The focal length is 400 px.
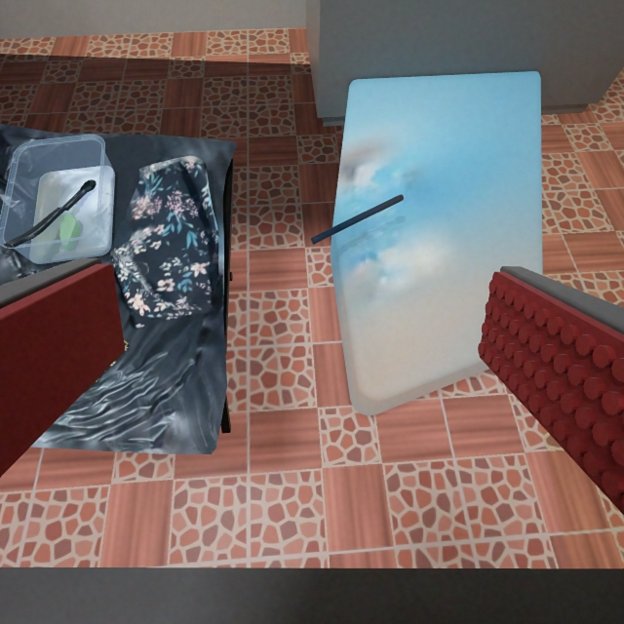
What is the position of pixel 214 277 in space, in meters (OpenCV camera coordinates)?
(-0.135, -0.048, 0.557)

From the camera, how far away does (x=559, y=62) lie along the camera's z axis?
1144 millimetres

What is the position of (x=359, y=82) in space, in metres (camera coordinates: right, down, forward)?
(0.133, -0.647, 1.129)

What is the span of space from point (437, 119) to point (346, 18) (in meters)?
0.34

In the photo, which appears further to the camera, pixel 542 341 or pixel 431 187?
pixel 431 187

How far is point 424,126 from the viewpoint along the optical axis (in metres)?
1.05

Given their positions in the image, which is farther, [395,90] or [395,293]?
[395,90]

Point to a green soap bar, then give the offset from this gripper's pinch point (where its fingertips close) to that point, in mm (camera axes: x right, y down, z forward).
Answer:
(70, 222), offset (-343, -123, 466)

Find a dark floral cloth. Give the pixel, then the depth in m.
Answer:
(164, 229), 0.593 m

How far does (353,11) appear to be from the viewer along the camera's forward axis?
3.209 feet

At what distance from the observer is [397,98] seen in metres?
1.10

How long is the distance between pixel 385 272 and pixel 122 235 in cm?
50.7

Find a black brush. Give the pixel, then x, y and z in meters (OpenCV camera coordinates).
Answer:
(28,235), at (-0.368, -0.099, 0.520)

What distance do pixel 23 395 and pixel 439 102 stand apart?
124.9cm

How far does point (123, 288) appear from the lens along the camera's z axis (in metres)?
0.55

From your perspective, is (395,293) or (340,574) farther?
(395,293)

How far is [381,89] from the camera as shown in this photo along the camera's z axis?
111.7 centimetres

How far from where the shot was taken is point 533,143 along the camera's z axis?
102.8 centimetres

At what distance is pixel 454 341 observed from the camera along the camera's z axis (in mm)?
780

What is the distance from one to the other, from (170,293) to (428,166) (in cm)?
73.4
